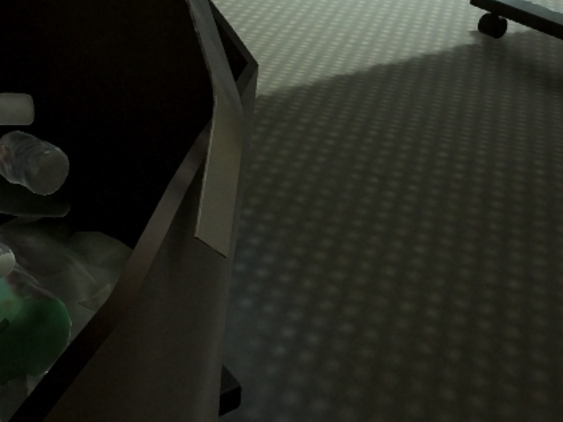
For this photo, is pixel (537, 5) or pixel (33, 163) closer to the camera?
pixel (33, 163)
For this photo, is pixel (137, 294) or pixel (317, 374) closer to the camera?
pixel (137, 294)
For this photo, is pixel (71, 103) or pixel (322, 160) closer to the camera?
pixel (71, 103)
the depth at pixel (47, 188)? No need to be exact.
0.33 metres
